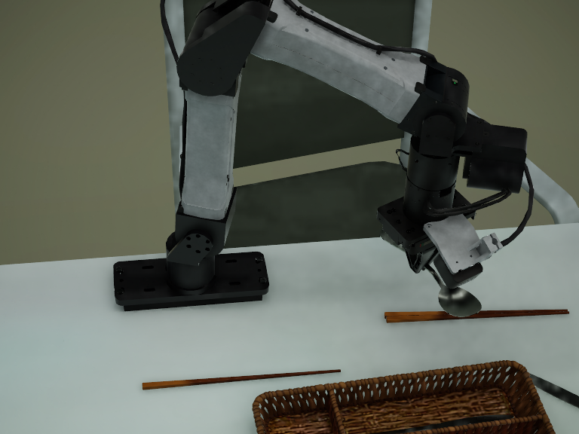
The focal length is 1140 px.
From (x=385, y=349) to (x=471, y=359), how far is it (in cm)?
10.9

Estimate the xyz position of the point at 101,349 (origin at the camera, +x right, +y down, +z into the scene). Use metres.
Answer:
(-0.235, 0.166, 1.424)

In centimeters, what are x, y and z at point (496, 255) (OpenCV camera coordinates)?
(28.7, 5.3, 157.8)

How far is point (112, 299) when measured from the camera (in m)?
1.486

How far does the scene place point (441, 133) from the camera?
1.207 meters

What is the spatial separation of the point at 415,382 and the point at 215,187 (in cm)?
33.4

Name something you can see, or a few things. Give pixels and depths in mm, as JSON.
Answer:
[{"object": "chopstick", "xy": [433, 317], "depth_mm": 1481}, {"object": "silver table knife", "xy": [541, 383], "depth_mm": 1416}, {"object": "brown wicker cutlery tray", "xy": [466, 395], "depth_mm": 1394}, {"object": "silver spoon", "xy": [460, 308], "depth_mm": 1360}]

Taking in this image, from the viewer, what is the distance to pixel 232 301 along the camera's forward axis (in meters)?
1.489

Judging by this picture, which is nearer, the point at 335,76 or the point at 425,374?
the point at 335,76

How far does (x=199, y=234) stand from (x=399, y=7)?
2.483ft

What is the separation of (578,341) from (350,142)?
0.739 meters

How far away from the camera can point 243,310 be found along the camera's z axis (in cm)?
148.2

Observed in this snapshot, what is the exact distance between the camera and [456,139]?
1216 mm

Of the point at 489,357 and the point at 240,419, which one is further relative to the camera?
the point at 489,357

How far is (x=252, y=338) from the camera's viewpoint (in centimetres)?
144.9

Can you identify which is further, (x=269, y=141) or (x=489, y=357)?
(x=269, y=141)

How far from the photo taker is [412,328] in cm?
147.4

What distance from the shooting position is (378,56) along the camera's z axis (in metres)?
1.191
